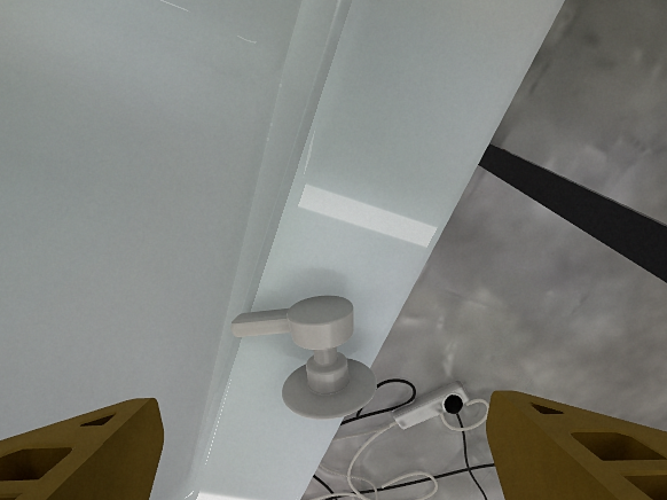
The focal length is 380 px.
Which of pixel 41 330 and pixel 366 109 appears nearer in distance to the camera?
pixel 366 109

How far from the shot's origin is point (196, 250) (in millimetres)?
353

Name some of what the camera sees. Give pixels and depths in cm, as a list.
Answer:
- white power strip [444,396]: 97.9 cm

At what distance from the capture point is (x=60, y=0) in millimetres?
472

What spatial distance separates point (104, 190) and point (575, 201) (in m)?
0.52

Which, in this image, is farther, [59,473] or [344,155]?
[344,155]

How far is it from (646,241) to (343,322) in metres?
0.37

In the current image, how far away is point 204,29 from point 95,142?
24.8 cm

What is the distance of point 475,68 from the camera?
5.17 inches

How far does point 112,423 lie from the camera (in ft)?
0.24

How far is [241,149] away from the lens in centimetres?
43.2

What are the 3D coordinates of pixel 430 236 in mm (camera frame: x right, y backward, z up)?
(41, -160, 6)

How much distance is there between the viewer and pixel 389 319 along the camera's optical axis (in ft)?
0.59

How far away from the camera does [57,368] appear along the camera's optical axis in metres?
0.27

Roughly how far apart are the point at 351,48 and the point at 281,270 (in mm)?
89

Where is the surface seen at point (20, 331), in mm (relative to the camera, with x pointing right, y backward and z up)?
(-227, -276, -59)

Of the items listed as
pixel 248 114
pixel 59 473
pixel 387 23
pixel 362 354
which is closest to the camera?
pixel 59 473

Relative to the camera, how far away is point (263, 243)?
0.17m
